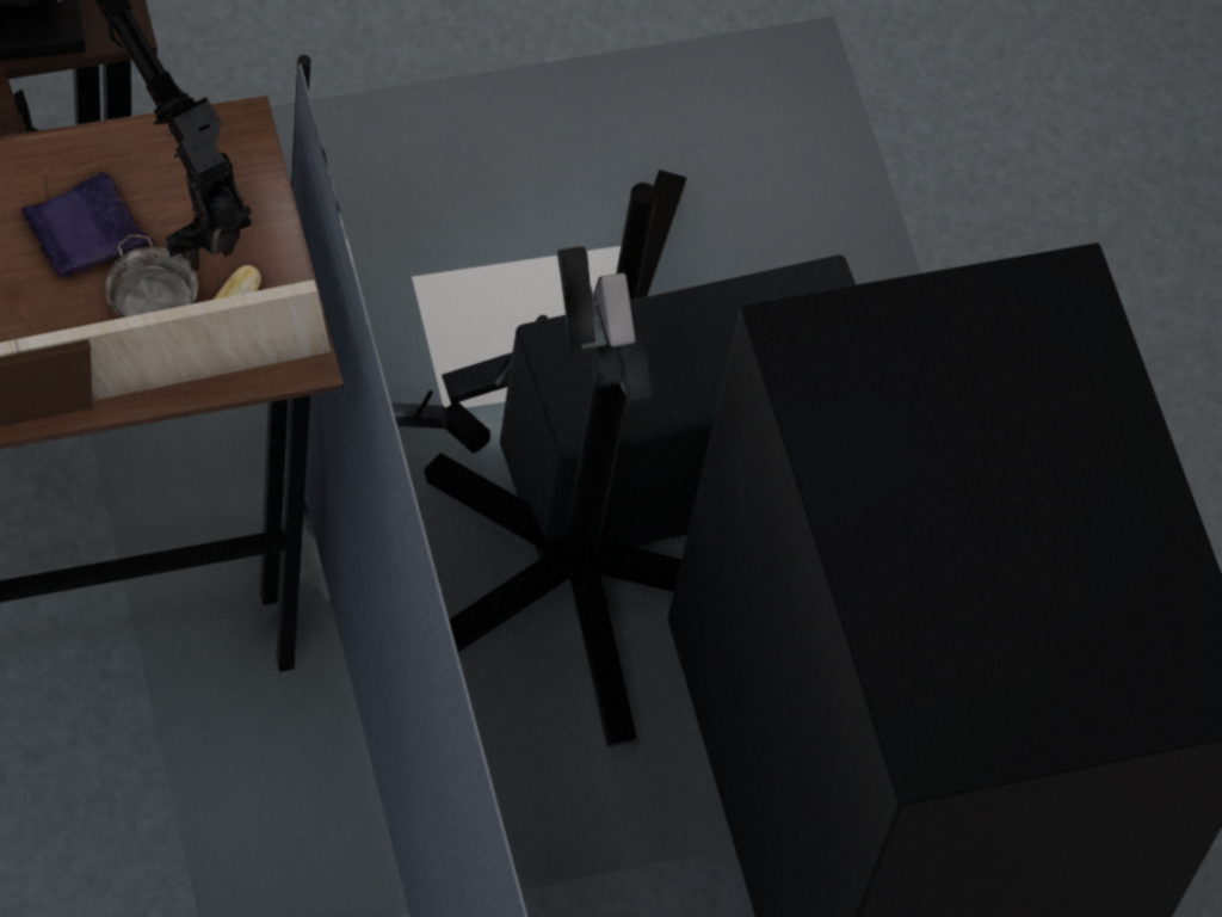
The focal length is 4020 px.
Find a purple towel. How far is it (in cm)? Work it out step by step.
Position in the image: (104, 220)
Edges: (41, 245), (126, 206)
Apparent size = sqrt((126 - 41)^2 + (245 - 206)^2) = 94 px
Real size ≈ 10.7 cm
Depth = focal length * real size / apparent size = 4020 * 10.7 / 94 = 457.6 cm
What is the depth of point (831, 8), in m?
5.68
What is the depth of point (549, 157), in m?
5.52
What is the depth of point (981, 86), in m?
5.64
